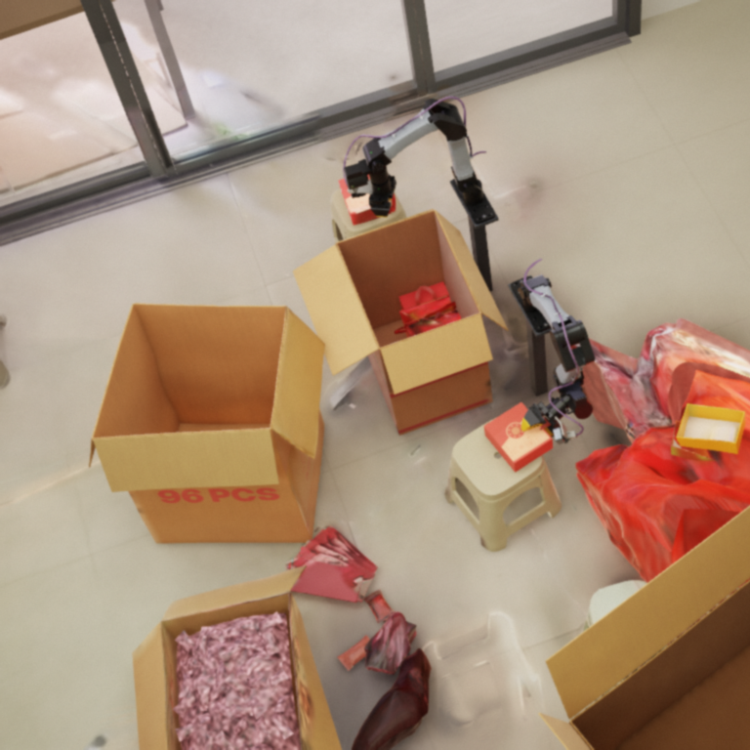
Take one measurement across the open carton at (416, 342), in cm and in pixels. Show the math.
True span ~ 66.7 cm
Edges: (373, 229), (445, 418)
Span in pixels = sqrt((445 - 373)**2 + (418 - 229)**2) = 202 px
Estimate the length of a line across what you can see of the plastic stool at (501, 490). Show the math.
True span ~ 34.5 cm
Edges: (467, 434), (524, 526)
Span in pixels = sqrt((524 - 467)**2 + (526 - 434)**2) = 108 px
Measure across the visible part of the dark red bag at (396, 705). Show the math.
True span ~ 14.1 cm
Edges: (381, 696), (421, 721)
Span in pixels = sqrt((421 - 381)**2 + (721 - 696)**2) = 47 px
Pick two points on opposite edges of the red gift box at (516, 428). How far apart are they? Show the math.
True span ~ 17.3 cm
Edges: (505, 411), (536, 458)
Span in pixels = sqrt((536 - 505)**2 + (458 - 411)**2) = 56 px
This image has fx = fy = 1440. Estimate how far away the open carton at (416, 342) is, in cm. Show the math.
Distance = focal length * true span / span in pixels = 1440 * 66.7 / 202 = 475.5 cm
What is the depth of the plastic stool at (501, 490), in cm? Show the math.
Distance = focal length * true span / span in pixels = 1440 * 34.5 / 108 = 460.0 cm
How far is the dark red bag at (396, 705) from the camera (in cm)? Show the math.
Distance = focal length * true span / span in pixels = 1440 * 14.1 / 47 = 432.0 cm
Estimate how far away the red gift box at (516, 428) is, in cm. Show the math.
Distance = focal length * true span / span in pixels = 1440 * 17.3 / 56 = 444.9 cm
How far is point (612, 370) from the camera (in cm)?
434.5
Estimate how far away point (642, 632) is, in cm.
362.9
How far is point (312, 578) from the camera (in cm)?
443.4
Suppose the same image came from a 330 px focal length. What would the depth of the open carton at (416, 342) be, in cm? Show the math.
Distance = focal length * true span / span in pixels = 330 * 66.7 / 202 = 109.0 cm
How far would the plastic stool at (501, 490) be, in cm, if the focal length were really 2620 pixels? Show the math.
Distance = focal length * true span / span in pixels = 2620 * 34.5 / 108 = 836.9 cm
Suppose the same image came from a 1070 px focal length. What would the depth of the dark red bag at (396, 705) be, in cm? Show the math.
Distance = focal length * true span / span in pixels = 1070 * 14.1 / 47 = 321.0 cm
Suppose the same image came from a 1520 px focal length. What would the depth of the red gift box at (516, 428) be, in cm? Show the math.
Distance = focal length * true span / span in pixels = 1520 * 17.3 / 56 = 469.6 cm
